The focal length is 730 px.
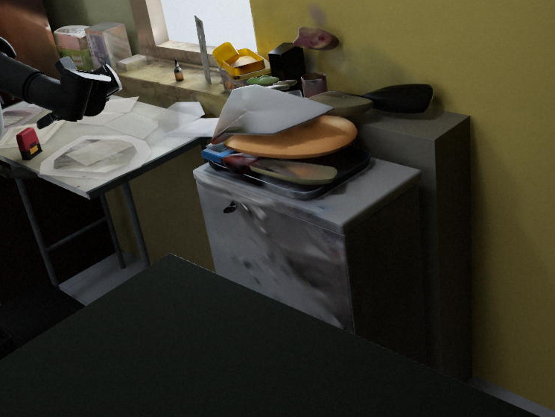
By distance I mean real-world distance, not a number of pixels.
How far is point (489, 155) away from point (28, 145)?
1424mm

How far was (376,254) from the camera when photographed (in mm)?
1867

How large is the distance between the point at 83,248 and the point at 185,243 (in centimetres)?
59.3

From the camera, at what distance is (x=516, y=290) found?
2157mm

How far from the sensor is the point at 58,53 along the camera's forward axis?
304.2 cm

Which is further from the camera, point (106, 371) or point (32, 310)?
point (32, 310)

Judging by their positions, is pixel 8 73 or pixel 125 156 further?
pixel 125 156

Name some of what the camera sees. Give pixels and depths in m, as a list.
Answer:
- translucent white sheet [202,124]: 2.384 m
- white angular sheet [245,116]: 1.959 m
- red self-inking stamp [23,140]: 2.308 m

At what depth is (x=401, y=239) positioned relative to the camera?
1940 millimetres

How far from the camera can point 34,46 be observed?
292.1cm

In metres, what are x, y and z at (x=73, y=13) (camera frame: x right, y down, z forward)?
(-0.894, -0.855, 3.177)

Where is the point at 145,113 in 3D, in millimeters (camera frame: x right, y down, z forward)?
(-467, -335, 2567)

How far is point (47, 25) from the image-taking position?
293.6 cm

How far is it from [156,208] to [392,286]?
1.41 m

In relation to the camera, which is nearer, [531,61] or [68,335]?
[68,335]

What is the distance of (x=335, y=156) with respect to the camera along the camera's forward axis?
80.25 inches

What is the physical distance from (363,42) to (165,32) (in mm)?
1028

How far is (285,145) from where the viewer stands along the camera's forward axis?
1.92 meters
